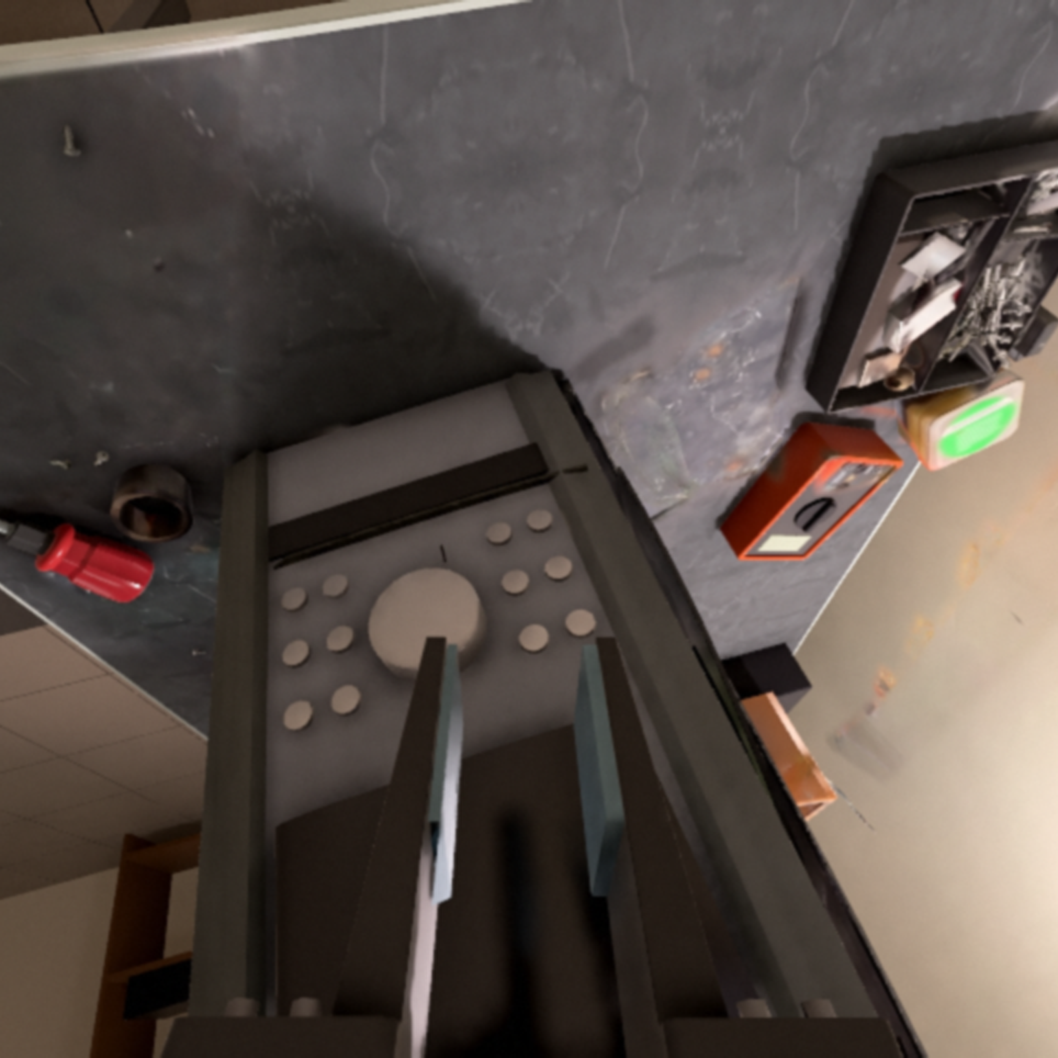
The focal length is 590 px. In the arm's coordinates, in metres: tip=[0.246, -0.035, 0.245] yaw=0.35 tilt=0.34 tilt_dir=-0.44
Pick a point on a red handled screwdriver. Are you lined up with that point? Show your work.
Red handled screwdriver: at (118, 561)
Where the gripper would land: (405, 272)
Error right in the picture ≈ -0.176 m
Error up in the picture ≈ -0.130 m
Picture right, in the arm's axes = (cos(yaw), sin(yaw)) = (cos(0.35), sin(0.35)) = (0.939, 0.343)
Picture up, in the arm's axes = (-sin(yaw), cos(yaw)) = (-0.343, 0.939)
Move = error right × picture right + error up × picture up = -0.176 × (0.939, 0.343) + (-0.130) × (-0.343, 0.939) = (-0.121, -0.182) m
Target = tip + move = (0.246, -0.035) + (-0.121, -0.182) = (0.125, -0.217) m
Length of the move = √((-0.121)² + (-0.182)²) = 0.219 m
Lined up (within 0.02 m)? 0.219 ≥ 0.02, so no
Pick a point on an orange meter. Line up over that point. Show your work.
Orange meter: at (842, 483)
Where the gripper would land: (405, 272)
Error right in the picture ≈ 0.279 m
Error up in the picture ≈ -0.169 m
Picture right, in the arm's axes = (cos(yaw), sin(yaw)) = (cos(0.35), sin(0.35)) = (0.939, 0.343)
Picture up, in the arm's axes = (-sin(yaw), cos(yaw)) = (-0.343, 0.939)
Move = error right × picture right + error up × picture up = 0.279 × (0.939, 0.343) + (-0.169) × (-0.343, 0.939) = (0.320, -0.063) m
Target = tip + move = (0.246, -0.035) + (0.320, -0.063) = (0.566, -0.098) m
Length of the move = √(0.320² + (-0.063)²) = 0.326 m
Already lined up (within 0.02 m)? 0.326 ≥ 0.02, so no
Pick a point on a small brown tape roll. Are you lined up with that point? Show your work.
Small brown tape roll: at (138, 482)
Where the gripper would land: (405, 272)
Error right in the picture ≈ -0.145 m
Error up in the picture ≈ -0.082 m
Picture right, in the arm's axes = (cos(yaw), sin(yaw)) = (cos(0.35), sin(0.35)) = (0.939, 0.343)
Picture up, in the arm's axes = (-sin(yaw), cos(yaw)) = (-0.343, 0.939)
Move = error right × picture right + error up × picture up = -0.145 × (0.939, 0.343) + (-0.082) × (-0.343, 0.939) = (-0.108, -0.127) m
Target = tip + move = (0.246, -0.035) + (-0.108, -0.127) = (0.138, -0.162) m
Length of the move = √((-0.108)² + (-0.127)²) = 0.167 m
Lined up (within 0.02 m)? 0.167 ≥ 0.02, so no
